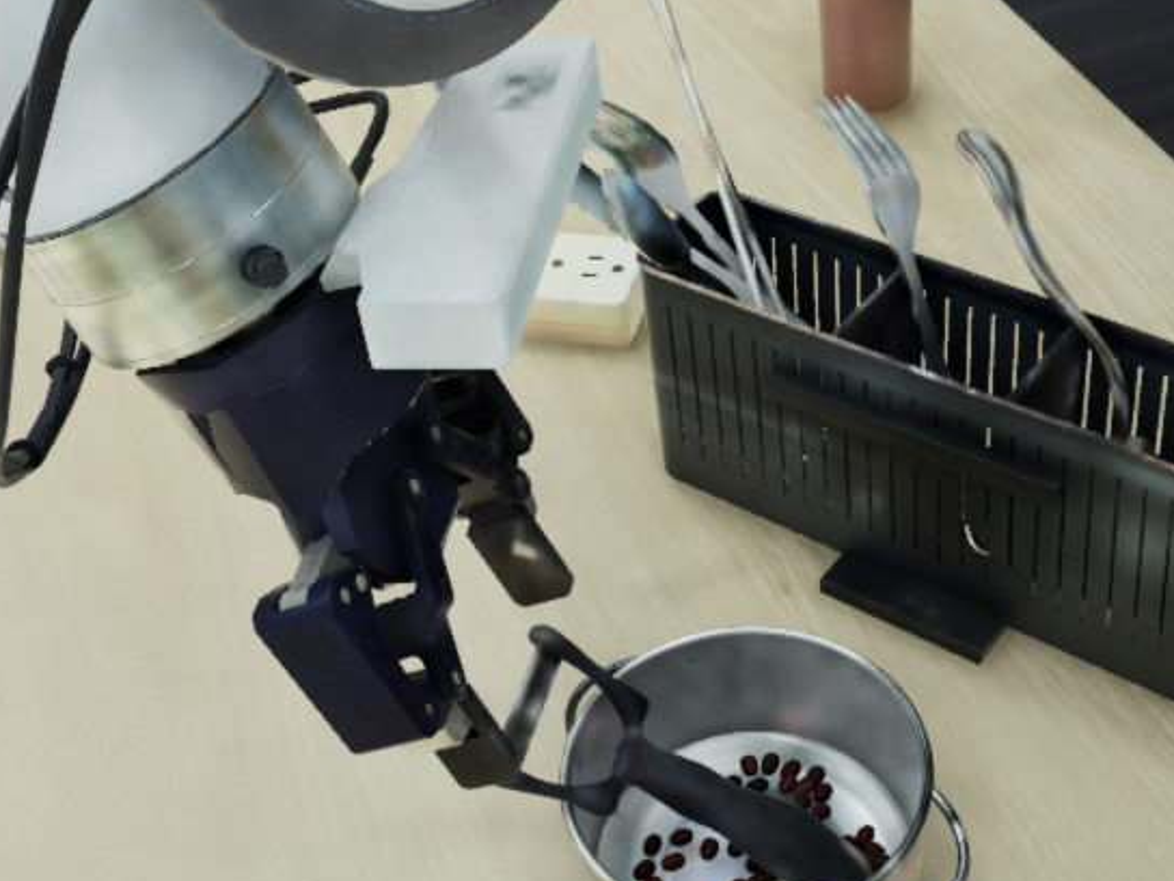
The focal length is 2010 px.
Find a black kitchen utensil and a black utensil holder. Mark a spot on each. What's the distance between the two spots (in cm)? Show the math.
Black kitchen utensil: pixel (760, 825), depth: about 65.9 cm
Black utensil holder: pixel (939, 592), depth: about 77.1 cm
Difference in the image plane: about 9.5 cm
Depth difference = 77.1 - 65.9 = 11.2 cm
Total distance = sqrt(difference in the image plane^2 + depth difference^2) = sqrt(9.5^2 + 11.2^2) = 14.7 cm
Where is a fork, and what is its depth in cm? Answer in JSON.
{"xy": [885, 180], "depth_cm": 76.0}
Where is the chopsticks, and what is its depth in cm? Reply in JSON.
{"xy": [708, 141], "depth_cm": 80.1}
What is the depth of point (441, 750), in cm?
61.0
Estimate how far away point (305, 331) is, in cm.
54.5
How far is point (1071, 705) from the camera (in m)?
0.732
